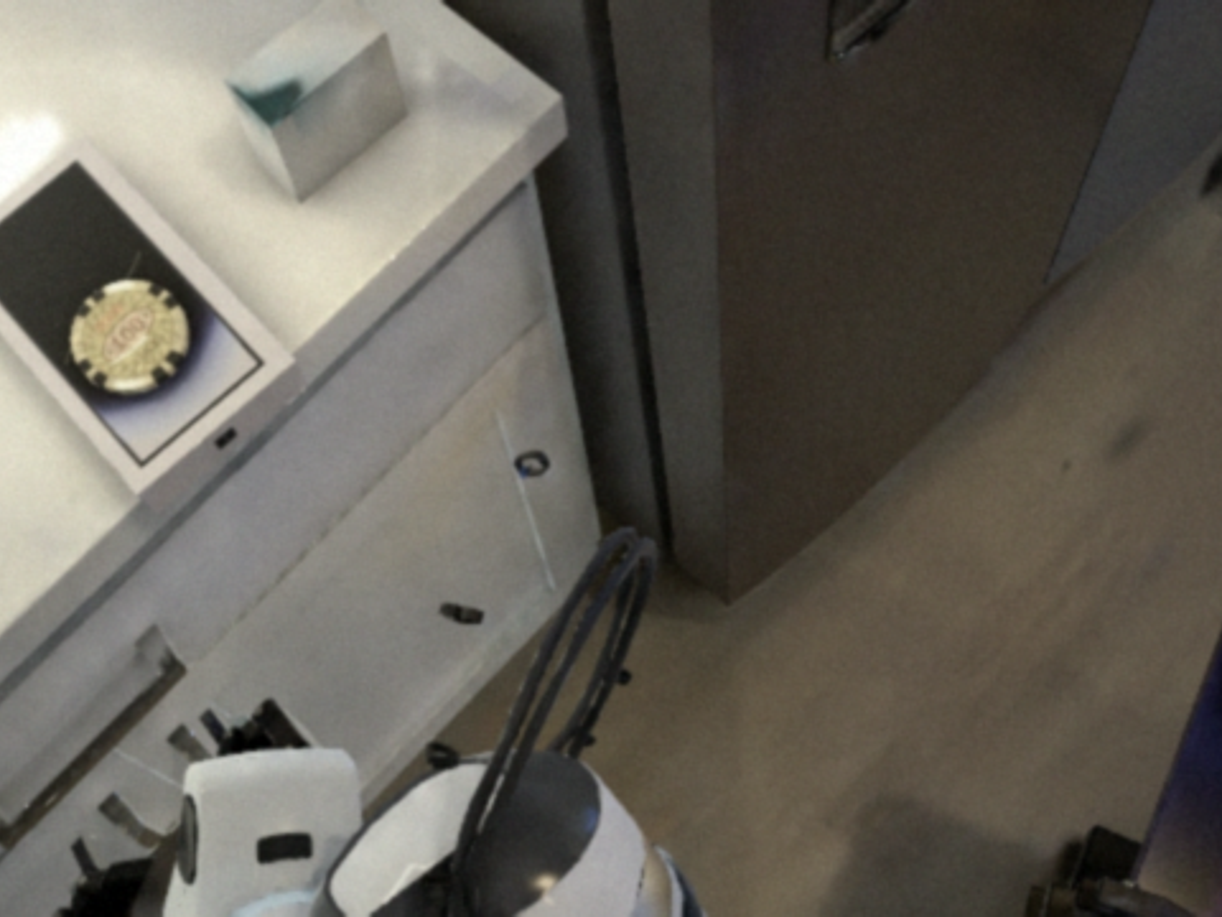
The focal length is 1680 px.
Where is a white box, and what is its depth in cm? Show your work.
Location: (87, 210)
Edge pixels: (43, 387), (198, 255)
Apparent size = √((198 − 43)² + (387 − 255)²) = 204 px
True size ≈ 9.8 cm
Distance = focal length × true size ÷ apparent size = 1680 × 9.8 ÷ 204 = 80.7 cm
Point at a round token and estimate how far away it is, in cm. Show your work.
Location: (141, 357)
Edge pixels: (71, 337), (187, 337)
Apparent size = 187 − 71 = 116 px
True size ≈ 5.8 cm
Distance = focal length × true size ÷ apparent size = 1680 × 5.8 ÷ 116 = 84.0 cm
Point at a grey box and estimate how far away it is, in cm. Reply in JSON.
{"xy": [301, 95], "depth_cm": 79.0}
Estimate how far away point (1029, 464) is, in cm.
170.1
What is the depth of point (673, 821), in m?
1.632
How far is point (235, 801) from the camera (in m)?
0.616
